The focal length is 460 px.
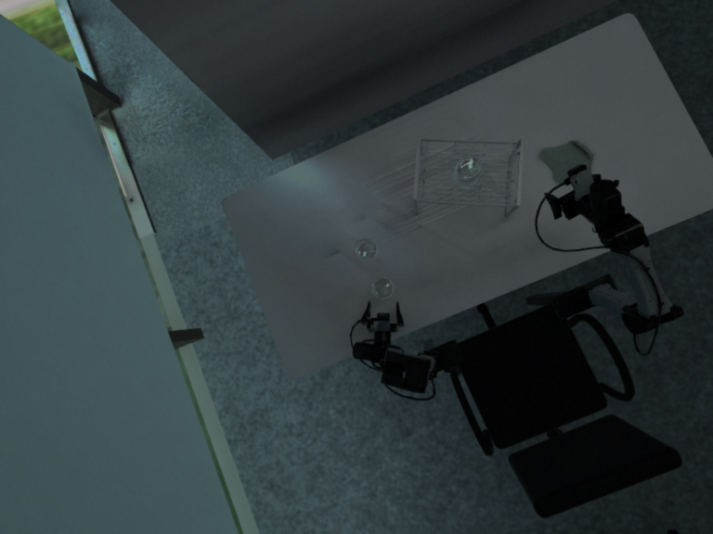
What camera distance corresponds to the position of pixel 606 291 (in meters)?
1.357

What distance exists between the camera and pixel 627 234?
42.55 inches

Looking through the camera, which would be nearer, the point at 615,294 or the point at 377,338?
the point at 615,294

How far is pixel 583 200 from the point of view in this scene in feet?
3.928

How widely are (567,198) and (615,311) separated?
0.364m

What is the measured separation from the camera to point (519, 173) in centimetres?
147.7

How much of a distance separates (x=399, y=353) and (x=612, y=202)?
64.0 centimetres

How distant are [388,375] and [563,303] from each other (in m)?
0.704

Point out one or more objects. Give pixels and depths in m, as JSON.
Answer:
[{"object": "clear glass jar", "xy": [466, 168], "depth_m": 1.420}, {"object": "metal wire shelf", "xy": [416, 180], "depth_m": 1.522}]

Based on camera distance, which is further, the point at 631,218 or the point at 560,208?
the point at 560,208

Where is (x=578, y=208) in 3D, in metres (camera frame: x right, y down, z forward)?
(0.580, -0.154, 1.209)

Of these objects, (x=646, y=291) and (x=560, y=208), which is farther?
(x=560, y=208)

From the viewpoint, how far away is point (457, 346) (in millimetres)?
1612

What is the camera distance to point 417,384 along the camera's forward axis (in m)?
1.224

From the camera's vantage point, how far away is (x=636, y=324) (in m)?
1.164

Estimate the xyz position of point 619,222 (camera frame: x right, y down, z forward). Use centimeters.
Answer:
(62.7, -10.5, 110.4)

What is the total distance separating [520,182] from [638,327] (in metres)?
0.558

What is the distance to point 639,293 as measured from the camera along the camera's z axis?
112.3cm
